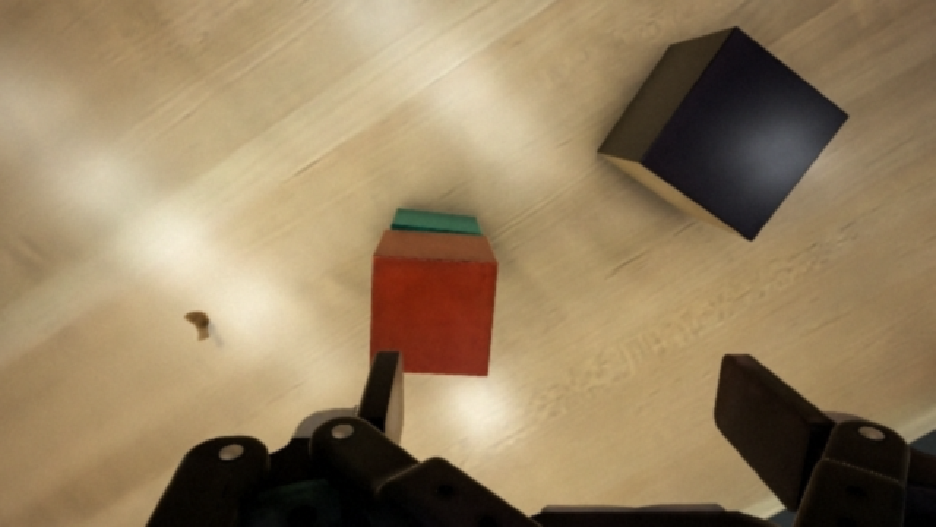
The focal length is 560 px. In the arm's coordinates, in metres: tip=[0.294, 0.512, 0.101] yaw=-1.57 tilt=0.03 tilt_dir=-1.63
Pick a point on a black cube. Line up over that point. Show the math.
Black cube: pixel (736, 97)
Spot straight below the gripper: (497, 239)
Gap right in the picture ~ 0.092 m
Gap up in the picture ~ 0.078 m
Picture right, in the arm's axes = (cos(yaw), sin(yaw)) = (cos(-1.57), sin(-1.57)) = (0.001, -1.000)
Picture up, in the arm's axes = (-sin(yaw), cos(yaw)) = (1.000, 0.001)
Move = gap right * picture right + gap up * picture up = 0.092 * (0.001, -1.000) + 0.078 * (1.000, 0.001) = (0.078, -0.092) m
Target = tip + move = (0.294, 0.512) + (0.078, -0.092) = (0.372, 0.420) m
Length of the move = sqrt(0.078**2 + (-0.092)**2) = 0.121 m
Lined up already (within 0.02 m)? 0.121 >= 0.02, so no
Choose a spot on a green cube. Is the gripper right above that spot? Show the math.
Green cube: pixel (429, 220)
Spot straight below the gripper: (497, 239)
Gap right in the picture ~ -0.038 m
Gap up in the picture ~ 0.015 m
Picture right, in the arm's axes = (cos(yaw), sin(yaw)) = (cos(-1.57), sin(-1.57)) = (0.001, -1.000)
Picture up, in the arm's axes = (-sin(yaw), cos(yaw)) = (1.000, 0.001)
Move = gap right * picture right + gap up * picture up = -0.038 * (0.001, -1.000) + 0.015 * (1.000, 0.001) = (0.015, 0.038) m
Target = tip + move = (0.294, 0.512) + (0.015, 0.038) = (0.309, 0.550) m
Length of the move = sqrt(0.015**2 + 0.038**2) = 0.041 m
Lined up (within 0.02 m)? 0.041 >= 0.02, so no
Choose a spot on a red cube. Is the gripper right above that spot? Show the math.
Red cube: pixel (408, 277)
Spot straight below the gripper: (497, 239)
Gap right in the picture ~ -0.045 m
Gap up in the picture ~ 0.006 m, after correcting for the viewing angle (in raw pixels, the point is below the landing spot)
Picture right, in the arm's axes = (cos(yaw), sin(yaw)) = (cos(-1.57), sin(-1.57)) = (0.001, -1.000)
Picture up, in the arm's axes = (-sin(yaw), cos(yaw)) = (1.000, 0.001)
Move = gap right * picture right + gap up * picture up = -0.045 * (0.001, -1.000) + 0.006 * (1.000, 0.001) = (0.006, 0.045) m
Target = tip + move = (0.294, 0.512) + (0.006, 0.045) = (0.300, 0.557) m
Length of the move = sqrt(0.006**2 + 0.045**2) = 0.045 m
Lined up (within 0.02 m)? 0.045 >= 0.02, so no
